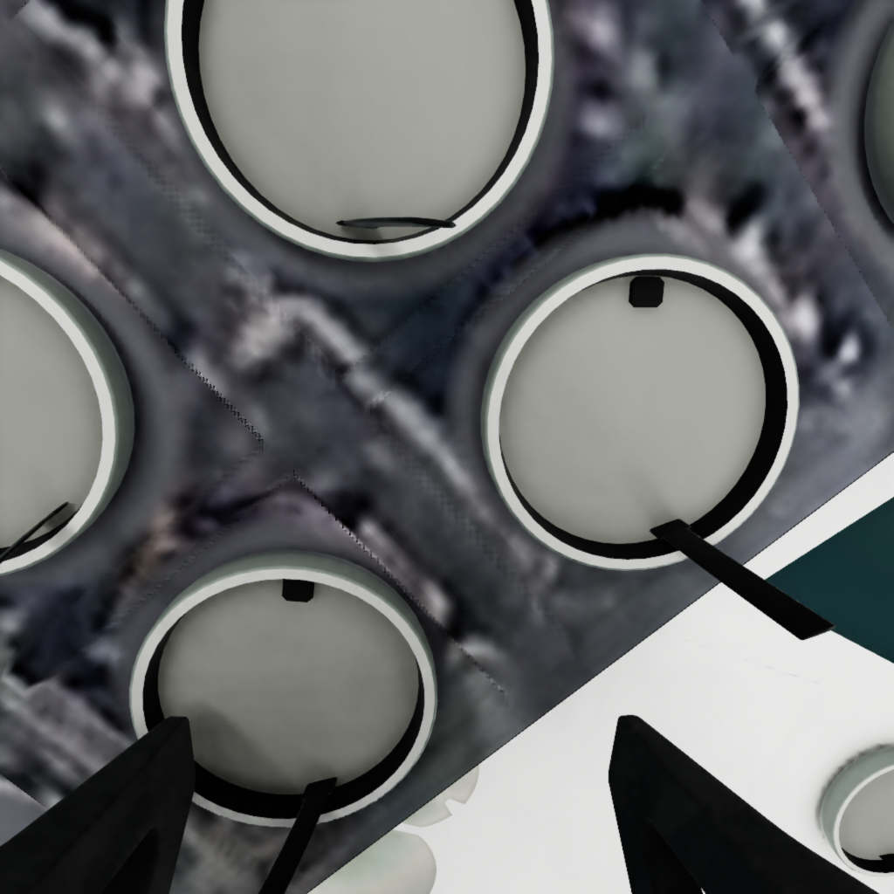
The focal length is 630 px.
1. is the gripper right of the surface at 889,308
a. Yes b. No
b. No
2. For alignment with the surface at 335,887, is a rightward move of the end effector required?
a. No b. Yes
a. No
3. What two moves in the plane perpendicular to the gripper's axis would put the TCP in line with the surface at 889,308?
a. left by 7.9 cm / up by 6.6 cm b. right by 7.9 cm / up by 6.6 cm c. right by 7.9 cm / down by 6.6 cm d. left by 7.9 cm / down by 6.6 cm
b. right by 7.9 cm / up by 6.6 cm
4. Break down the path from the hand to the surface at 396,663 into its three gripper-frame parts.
Left by 0.2 cm / up by 1.0 cm / forward by 0.7 cm.
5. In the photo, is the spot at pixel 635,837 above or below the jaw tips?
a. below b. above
a. below
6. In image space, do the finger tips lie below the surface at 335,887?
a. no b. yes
a. no
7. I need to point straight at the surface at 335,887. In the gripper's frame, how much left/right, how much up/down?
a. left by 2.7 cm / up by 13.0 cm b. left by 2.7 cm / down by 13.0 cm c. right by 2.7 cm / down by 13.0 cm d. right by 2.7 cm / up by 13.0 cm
b. left by 2.7 cm / down by 13.0 cm
